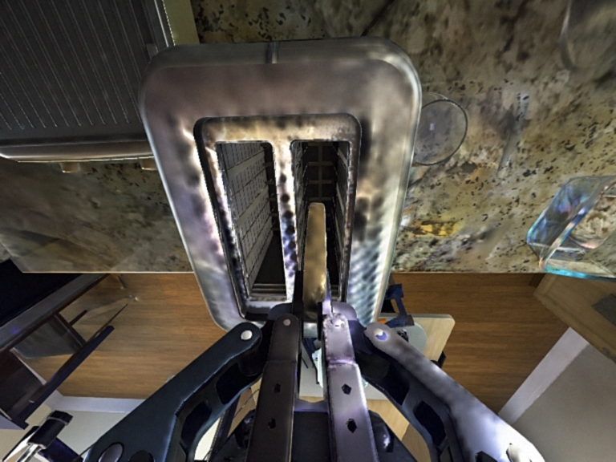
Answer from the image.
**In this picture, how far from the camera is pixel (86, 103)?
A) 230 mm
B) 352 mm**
A

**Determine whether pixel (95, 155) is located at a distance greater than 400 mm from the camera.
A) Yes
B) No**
B

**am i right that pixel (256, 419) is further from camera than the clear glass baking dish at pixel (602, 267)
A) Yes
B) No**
B

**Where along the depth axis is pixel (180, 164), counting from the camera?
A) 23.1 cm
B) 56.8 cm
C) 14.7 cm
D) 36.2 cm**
C

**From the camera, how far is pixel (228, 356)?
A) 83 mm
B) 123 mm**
A

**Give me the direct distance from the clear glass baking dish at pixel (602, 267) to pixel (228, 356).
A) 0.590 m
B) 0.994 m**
A

